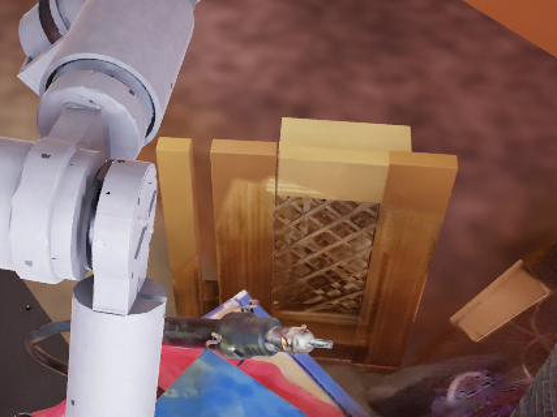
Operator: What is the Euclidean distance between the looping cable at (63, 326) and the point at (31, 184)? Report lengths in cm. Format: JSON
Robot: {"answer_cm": 57.7}
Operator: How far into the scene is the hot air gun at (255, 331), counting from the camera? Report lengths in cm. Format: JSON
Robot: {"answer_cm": 70.4}
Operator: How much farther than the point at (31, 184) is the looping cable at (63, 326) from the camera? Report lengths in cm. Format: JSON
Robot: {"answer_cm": 54.1}
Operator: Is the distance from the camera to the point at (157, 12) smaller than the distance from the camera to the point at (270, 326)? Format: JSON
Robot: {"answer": true}
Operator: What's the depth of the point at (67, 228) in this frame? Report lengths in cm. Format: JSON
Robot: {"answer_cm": 35.9}
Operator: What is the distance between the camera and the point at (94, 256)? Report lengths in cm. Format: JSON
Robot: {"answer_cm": 36.5}
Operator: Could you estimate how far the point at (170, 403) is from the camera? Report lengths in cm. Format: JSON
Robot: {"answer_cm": 67.3}
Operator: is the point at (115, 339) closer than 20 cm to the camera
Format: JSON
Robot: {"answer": false}
